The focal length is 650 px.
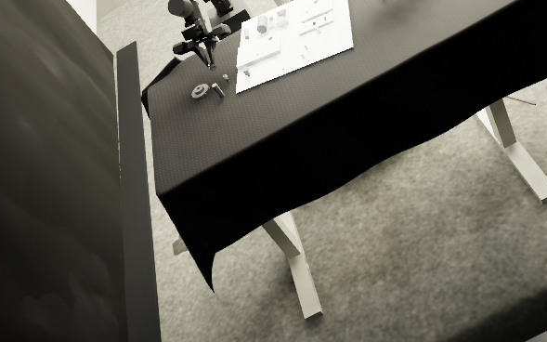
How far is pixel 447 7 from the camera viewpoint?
175.7 centimetres

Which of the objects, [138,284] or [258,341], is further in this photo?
[138,284]

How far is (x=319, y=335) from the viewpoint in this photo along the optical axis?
2.24m

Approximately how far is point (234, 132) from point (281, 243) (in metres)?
0.69

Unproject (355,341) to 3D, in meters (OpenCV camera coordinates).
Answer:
(0.272, 0.567, 2.154)

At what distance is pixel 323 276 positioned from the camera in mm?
2392

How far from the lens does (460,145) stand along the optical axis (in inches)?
97.71

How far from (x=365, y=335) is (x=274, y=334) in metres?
0.35

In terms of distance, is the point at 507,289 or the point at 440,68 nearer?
the point at 440,68

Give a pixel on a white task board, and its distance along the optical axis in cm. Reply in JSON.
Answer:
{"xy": [286, 47], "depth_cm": 199.7}

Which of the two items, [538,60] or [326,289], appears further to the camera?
[326,289]

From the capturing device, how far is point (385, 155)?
73.98 inches

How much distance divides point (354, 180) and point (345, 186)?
0.04m

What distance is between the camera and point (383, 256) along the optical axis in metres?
2.32

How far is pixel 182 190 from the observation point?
1.83 meters

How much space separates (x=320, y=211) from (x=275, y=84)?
83.7 centimetres

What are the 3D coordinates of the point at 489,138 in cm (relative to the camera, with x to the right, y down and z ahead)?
(82.4, -12.6, 243.5)

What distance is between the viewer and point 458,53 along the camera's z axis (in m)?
1.70
